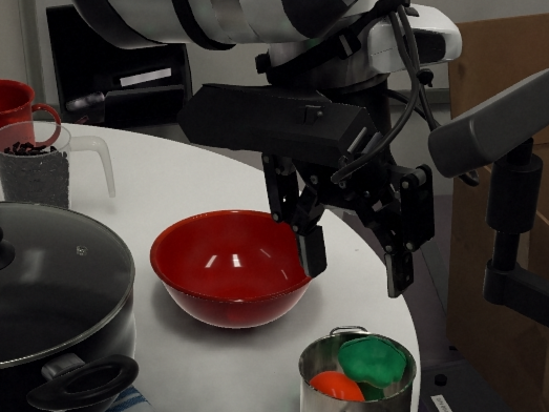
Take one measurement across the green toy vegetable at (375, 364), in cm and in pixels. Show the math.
Actual size: about 4.7 cm
Edge pixels: (354, 339), (390, 383)
Size in pixels = sqrt((390 - 354)^2 + (383 - 339)^2) = 57 px
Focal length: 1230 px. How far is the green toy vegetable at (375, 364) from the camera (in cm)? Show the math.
Depth = focal length * actual size / size in pixels = 1230 * 4.7 / 57 = 101.4 cm
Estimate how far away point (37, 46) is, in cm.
180.8
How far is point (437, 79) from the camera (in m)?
1.932
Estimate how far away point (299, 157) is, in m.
0.781
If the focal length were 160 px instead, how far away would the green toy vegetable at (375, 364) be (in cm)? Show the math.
Depth = focal length * actual size / size in pixels = 160 * 4.7 / 57 = 13.2 cm
